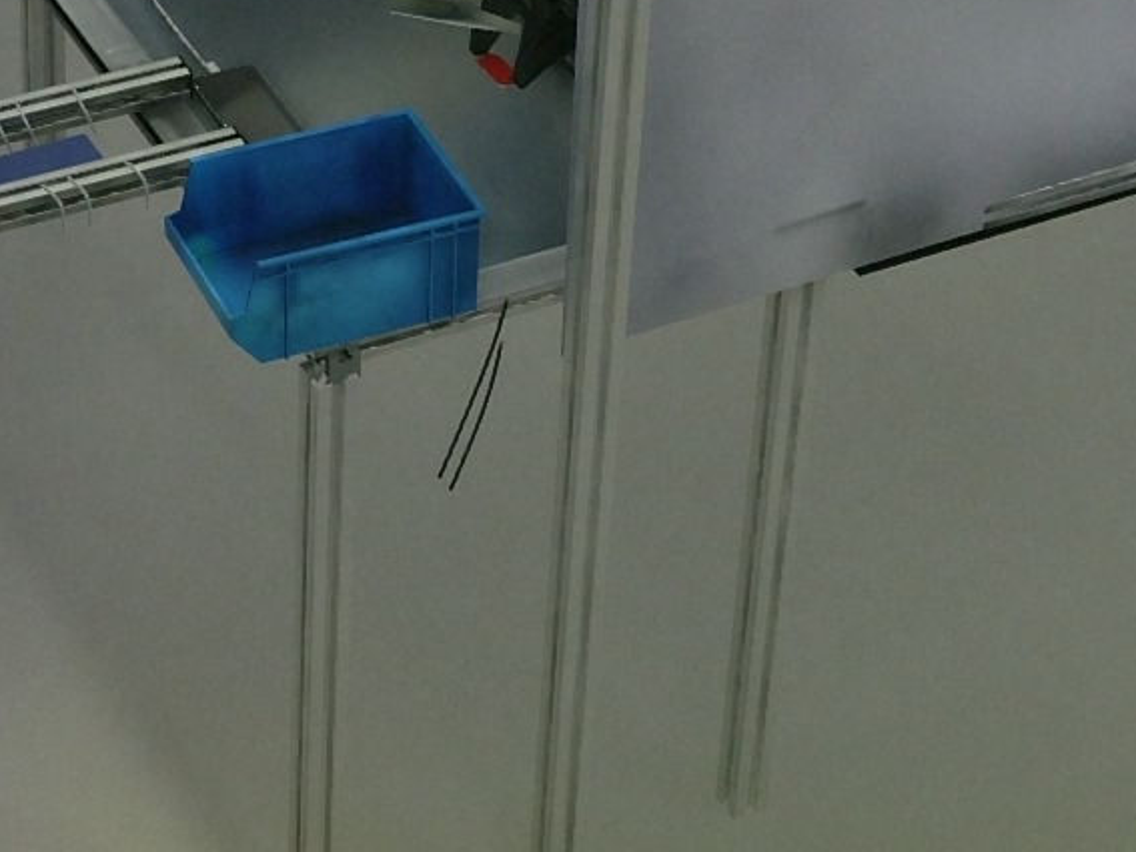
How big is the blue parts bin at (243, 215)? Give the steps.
Actual span ≈ 25.6 cm
Opposite edges: (187, 270), (480, 202)
Span in the image = sqrt((480 - 187)^2 + (270 - 202)^2) = 301 px
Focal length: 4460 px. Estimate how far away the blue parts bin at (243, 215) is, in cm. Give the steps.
Depth = focal length * actual span / span in the image = 4460 * 25.6 / 301 = 379.3 cm
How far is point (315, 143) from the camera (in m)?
3.887
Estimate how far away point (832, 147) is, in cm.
397.6
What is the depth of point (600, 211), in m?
3.806
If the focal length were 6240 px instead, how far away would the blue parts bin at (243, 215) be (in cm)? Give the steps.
Depth = focal length * actual span / span in the image = 6240 * 25.6 / 301 = 530.7 cm
